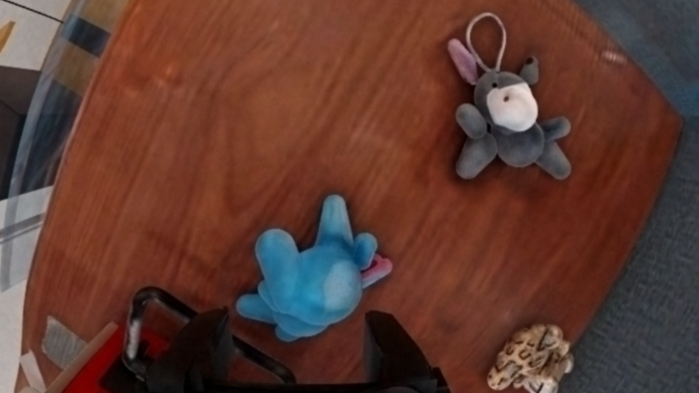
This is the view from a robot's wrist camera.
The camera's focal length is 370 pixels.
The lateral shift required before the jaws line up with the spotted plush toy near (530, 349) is 143 mm right.
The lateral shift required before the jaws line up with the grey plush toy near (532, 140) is 121 mm right.
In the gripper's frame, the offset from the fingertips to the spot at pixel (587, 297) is 210 mm right, 39 mm down and 70 mm forward.
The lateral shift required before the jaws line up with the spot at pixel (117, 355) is 109 mm left.
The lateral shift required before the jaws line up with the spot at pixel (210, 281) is 56 mm left.
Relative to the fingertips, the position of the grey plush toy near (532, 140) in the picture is higher.
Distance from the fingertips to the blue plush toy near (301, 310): 21 mm.
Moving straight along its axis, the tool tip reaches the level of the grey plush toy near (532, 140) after 40 mm.
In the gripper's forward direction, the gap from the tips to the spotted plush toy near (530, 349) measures 43 mm.
